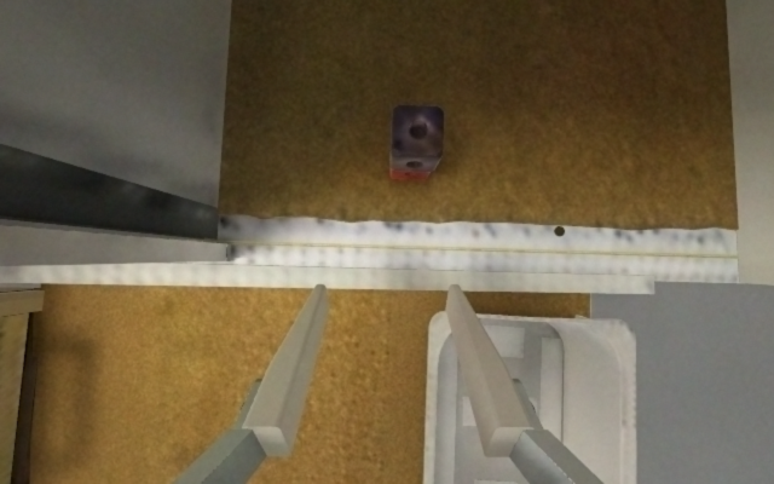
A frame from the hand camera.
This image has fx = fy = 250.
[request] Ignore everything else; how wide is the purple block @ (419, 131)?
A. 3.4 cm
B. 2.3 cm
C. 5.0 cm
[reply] A
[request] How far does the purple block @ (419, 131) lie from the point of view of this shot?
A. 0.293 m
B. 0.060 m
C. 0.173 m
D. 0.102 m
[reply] C
